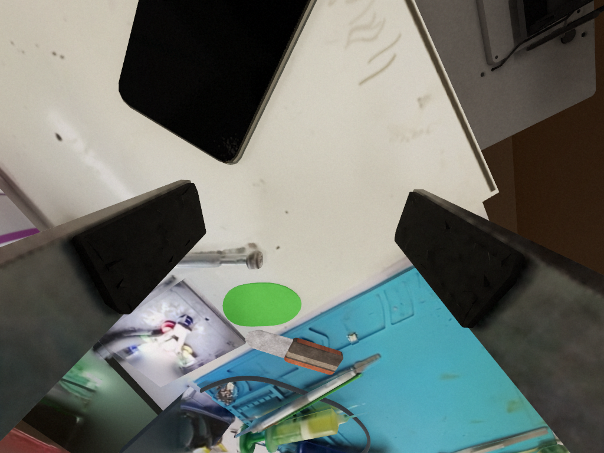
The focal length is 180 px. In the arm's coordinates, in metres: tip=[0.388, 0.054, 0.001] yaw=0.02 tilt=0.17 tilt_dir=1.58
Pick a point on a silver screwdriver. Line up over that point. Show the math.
Silver screwdriver: pixel (253, 260)
Spot straight below the gripper: (302, 193)
Error right in the image: about -0.036 m
Error up in the image: about -0.050 m
Image right, in the arm's axes = (cos(yaw), sin(yaw)) = (cos(0.02), sin(0.02)) = (1.000, 0.020)
Image up, in the arm's axes = (-sin(yaw), cos(yaw)) = (-0.020, 1.000)
Move = error right * image right + error up * image up = -0.036 * (1.000, 0.020) + (-0.050) * (-0.020, 1.000) = (-0.035, -0.051) m
New position = tip + move = (0.388, 0.054) + (-0.035, -0.051) = (0.353, 0.003) m
Length of the move = sqrt((-0.035)^2 + (-0.051)^2) = 0.062 m
Lined up before moving (within 0.02 m)? 0.062 >= 0.02, so no
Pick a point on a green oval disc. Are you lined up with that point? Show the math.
Green oval disc: pixel (254, 301)
Spot straight below the gripper: (302, 193)
Error right in the image: about -0.040 m
Error up in the image: about -0.098 m
Image right, in the arm's axes = (cos(yaw), sin(yaw)) = (cos(0.02), sin(0.02)) = (1.000, 0.020)
Image up, in the arm's axes = (-sin(yaw), cos(yaw)) = (-0.020, 1.000)
Move = error right * image right + error up * image up = -0.040 * (1.000, 0.020) + (-0.098) * (-0.020, 1.000) = (-0.038, -0.099) m
New position = tip + move = (0.388, 0.054) + (-0.038, -0.099) = (0.350, -0.045) m
Length of the move = sqrt((-0.038)^2 + (-0.099)^2) = 0.106 m
Lined up (within 0.02 m)? 0.106 >= 0.02, so no
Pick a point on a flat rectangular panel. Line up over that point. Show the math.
Flat rectangular panel: pixel (144, 341)
Spot straight below the gripper: (302, 193)
Error right in the image: about -0.150 m
Error up in the image: about -0.149 m
Image right, in the arm's axes = (cos(yaw), sin(yaw)) = (cos(0.02), sin(0.02)) = (1.000, 0.020)
Image up, in the arm's axes = (-sin(yaw), cos(yaw)) = (-0.020, 1.000)
Move = error right * image right + error up * image up = -0.150 * (1.000, 0.020) + (-0.149) * (-0.020, 1.000) = (-0.147, -0.152) m
New position = tip + move = (0.388, 0.054) + (-0.147, -0.152) = (0.241, -0.098) m
Length of the move = sqrt((-0.147)^2 + (-0.152)^2) = 0.211 m
Lined up before moving (within 0.02 m)? 0.211 >= 0.02, so no
